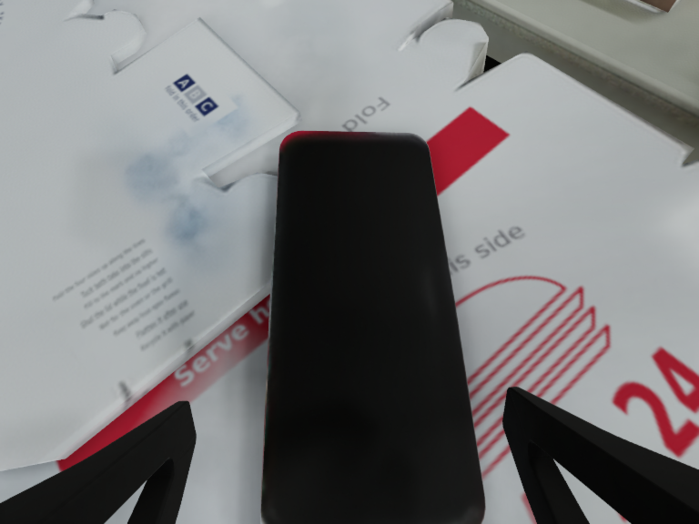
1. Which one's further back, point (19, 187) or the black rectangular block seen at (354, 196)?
It's point (19, 187).
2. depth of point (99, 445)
0.161 m.
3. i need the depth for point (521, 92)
It's roughly 0.208 m from the lens.
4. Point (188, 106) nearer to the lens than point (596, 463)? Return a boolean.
false
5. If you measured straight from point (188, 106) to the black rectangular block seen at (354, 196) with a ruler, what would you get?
Best guess: 0.117 m.
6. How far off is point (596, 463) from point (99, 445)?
Estimated: 0.176 m.
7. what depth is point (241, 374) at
It's about 0.168 m away.
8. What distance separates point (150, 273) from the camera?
0.183 m or so.
